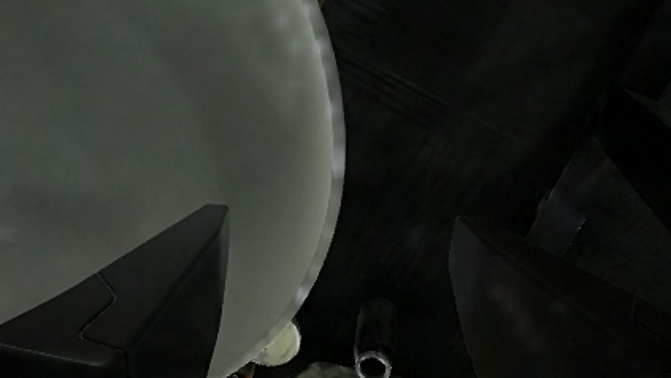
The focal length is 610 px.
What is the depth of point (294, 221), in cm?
17.3
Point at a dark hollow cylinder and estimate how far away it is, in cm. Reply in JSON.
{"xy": [378, 354], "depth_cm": 102.6}
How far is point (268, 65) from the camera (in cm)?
18.9
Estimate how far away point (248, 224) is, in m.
0.198
